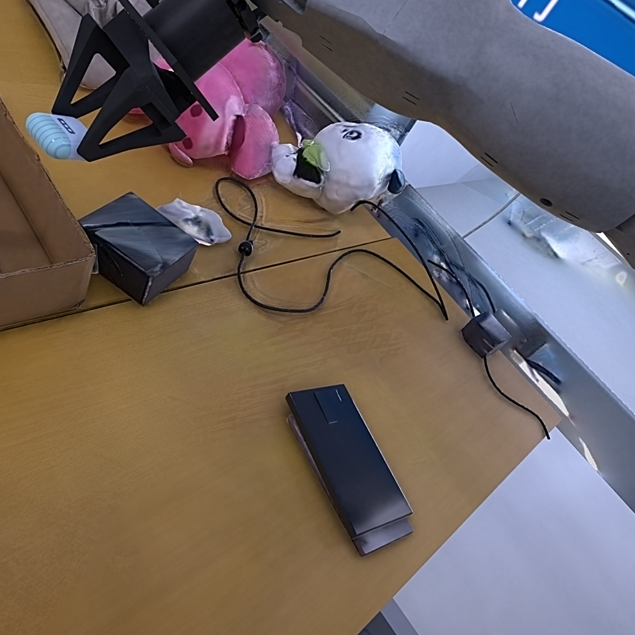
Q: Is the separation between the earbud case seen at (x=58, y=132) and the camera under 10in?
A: no
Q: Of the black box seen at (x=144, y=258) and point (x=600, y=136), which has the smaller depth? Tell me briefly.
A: Going with point (x=600, y=136).
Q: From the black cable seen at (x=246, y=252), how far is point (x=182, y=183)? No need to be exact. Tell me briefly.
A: Estimated: 6in.
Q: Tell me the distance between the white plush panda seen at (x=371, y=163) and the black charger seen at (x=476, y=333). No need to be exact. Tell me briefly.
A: The distance is about 12in.
